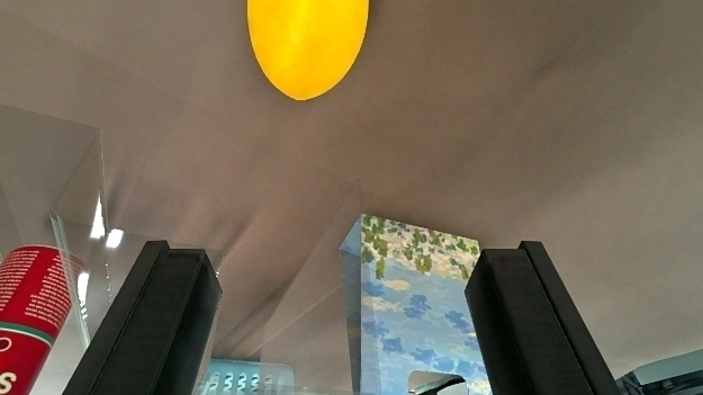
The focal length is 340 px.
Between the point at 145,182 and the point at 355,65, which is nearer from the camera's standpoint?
the point at 355,65

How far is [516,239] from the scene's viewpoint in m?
0.331

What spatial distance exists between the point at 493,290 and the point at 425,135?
0.174 m

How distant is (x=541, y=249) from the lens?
85mm

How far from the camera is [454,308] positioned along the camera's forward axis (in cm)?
28.0

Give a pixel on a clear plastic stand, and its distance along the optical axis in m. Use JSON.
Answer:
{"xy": [44, 165], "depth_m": 0.204}

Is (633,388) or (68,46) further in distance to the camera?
(633,388)

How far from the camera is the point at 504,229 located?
1.047ft

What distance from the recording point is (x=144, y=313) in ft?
0.233

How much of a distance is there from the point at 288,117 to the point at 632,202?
0.298 m

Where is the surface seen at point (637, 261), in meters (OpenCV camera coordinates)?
(0.301, 0.067, 0.370)

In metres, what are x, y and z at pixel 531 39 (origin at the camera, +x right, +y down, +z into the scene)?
(0.101, -0.089, 0.194)

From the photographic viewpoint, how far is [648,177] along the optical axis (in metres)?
0.279

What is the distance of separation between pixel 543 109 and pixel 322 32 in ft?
0.548

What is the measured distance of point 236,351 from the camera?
1.647 feet

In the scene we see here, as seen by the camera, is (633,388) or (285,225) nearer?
(285,225)

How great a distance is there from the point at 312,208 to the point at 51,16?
197 millimetres

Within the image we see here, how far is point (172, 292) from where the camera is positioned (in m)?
0.075
